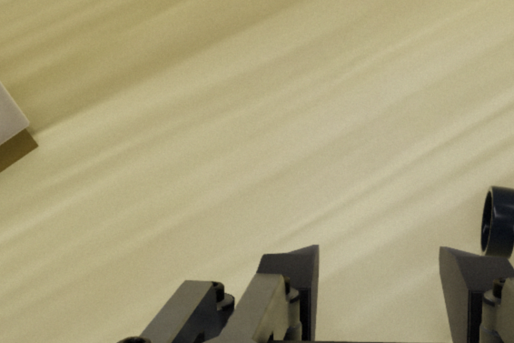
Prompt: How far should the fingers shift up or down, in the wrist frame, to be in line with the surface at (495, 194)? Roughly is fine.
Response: 0.01 metres up.

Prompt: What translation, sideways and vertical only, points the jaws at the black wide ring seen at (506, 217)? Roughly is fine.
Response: 0.04 metres right, then 0.00 metres up.

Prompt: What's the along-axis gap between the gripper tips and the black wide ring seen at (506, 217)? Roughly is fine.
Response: Approximately 0.03 metres.

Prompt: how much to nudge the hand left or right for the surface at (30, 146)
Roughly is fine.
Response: 0.12 metres left.

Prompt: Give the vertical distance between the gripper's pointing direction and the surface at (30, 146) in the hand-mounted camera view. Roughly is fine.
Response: 0.02 metres up.

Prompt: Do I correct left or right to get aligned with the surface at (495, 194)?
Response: Right.

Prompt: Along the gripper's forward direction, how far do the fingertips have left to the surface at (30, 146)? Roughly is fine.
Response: Approximately 0.06 metres.

